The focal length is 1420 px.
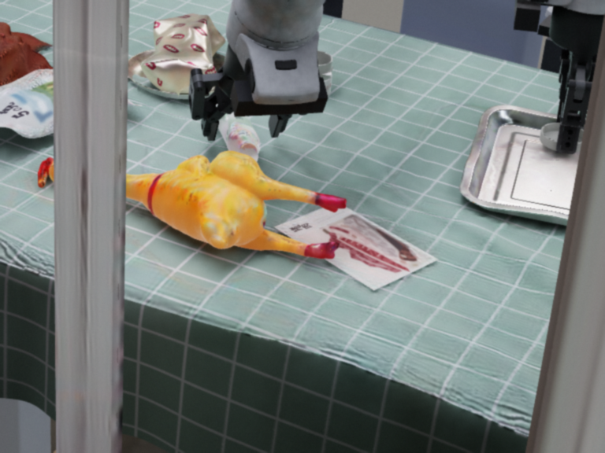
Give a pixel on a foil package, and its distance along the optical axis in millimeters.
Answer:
[172,46], 1653 millimeters

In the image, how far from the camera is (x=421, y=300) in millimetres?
1332

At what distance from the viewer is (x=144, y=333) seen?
131.1cm

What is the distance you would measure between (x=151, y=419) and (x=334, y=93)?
526 millimetres

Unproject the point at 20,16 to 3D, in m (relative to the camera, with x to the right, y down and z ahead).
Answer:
(-0.363, -0.270, 1.832)

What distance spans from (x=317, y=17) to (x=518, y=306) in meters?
0.34

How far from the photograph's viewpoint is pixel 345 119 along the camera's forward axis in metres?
1.65

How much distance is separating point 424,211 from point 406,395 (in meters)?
0.30

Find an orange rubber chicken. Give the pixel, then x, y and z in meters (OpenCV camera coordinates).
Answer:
(238, 219), at (-0.061, -0.007, 1.344)

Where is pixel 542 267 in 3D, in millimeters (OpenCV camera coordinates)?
(233, 39, 1385)

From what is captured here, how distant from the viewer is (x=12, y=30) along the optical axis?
1792 mm

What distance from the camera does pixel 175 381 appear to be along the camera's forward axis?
1.32 m

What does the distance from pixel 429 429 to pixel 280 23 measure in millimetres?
404

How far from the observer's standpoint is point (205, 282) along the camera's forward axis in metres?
1.33

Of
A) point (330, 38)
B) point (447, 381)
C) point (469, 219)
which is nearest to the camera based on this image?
point (447, 381)

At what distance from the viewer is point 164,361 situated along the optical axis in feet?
4.31

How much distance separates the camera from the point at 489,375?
123.6 centimetres

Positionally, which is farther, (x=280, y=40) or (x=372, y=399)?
(x=280, y=40)

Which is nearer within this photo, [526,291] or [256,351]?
[256,351]
